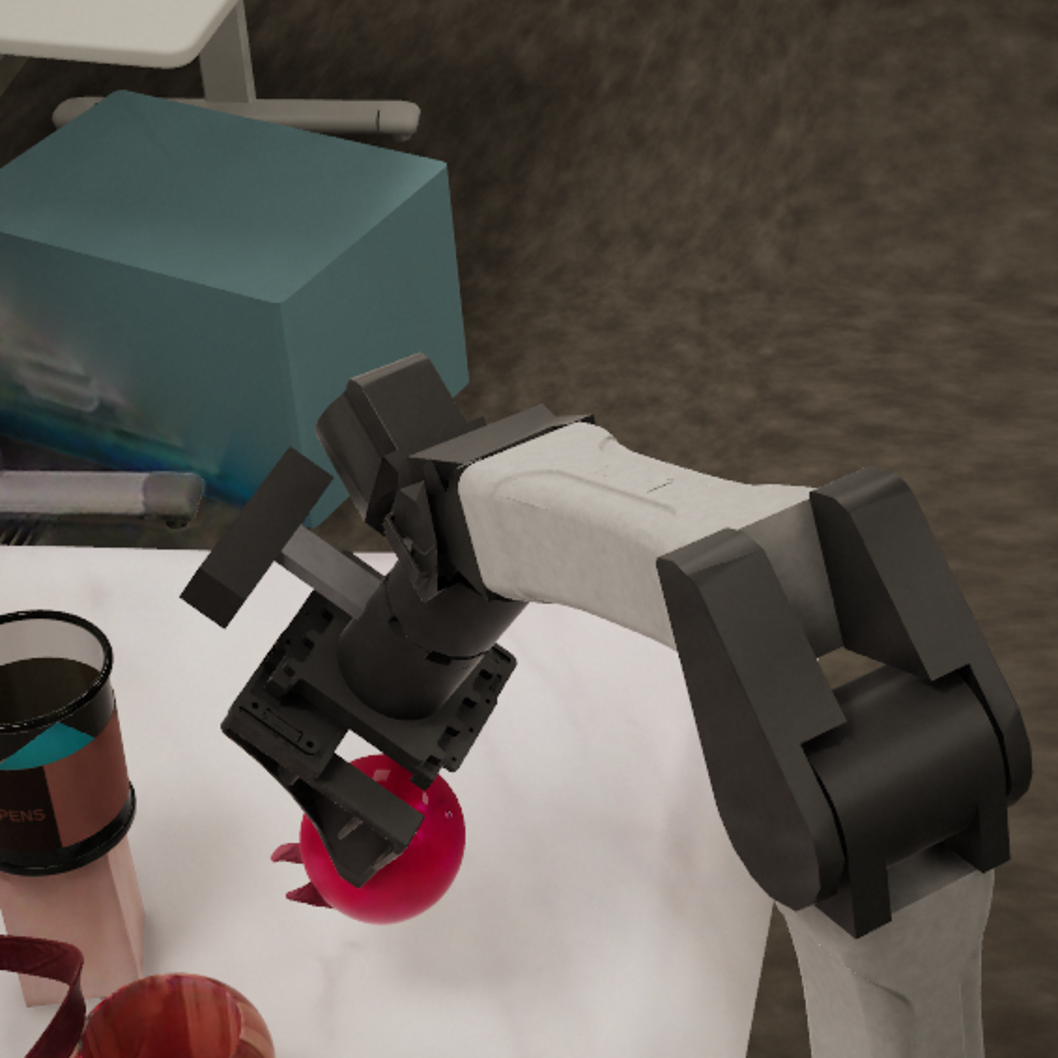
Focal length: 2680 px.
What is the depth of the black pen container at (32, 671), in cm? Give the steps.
Physical span ≈ 12.9 cm
Edge pixels: (0, 615), (78, 867)
Span in the image = √((78 − 0)² + (867 − 615)²) = 264 px
Depth = focal length × physical span ÷ span in the image = 2680 × 12.9 ÷ 264 = 131.0 cm
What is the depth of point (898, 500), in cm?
90.8
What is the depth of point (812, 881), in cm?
87.6
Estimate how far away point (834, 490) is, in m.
0.91
